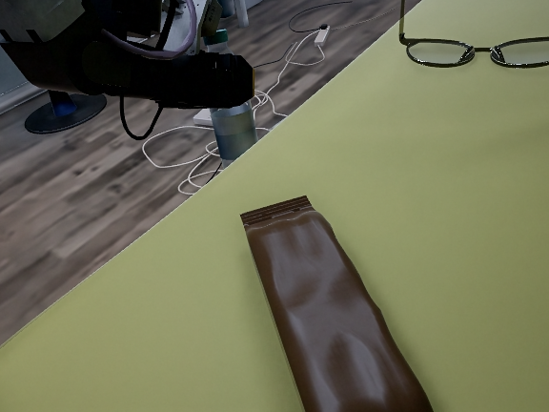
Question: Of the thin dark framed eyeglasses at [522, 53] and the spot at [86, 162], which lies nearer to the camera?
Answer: The thin dark framed eyeglasses at [522, 53], by the look of it.

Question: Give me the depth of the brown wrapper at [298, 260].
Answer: I'd say 204 mm.

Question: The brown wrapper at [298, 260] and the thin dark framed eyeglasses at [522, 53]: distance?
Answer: I'd say 306 mm.

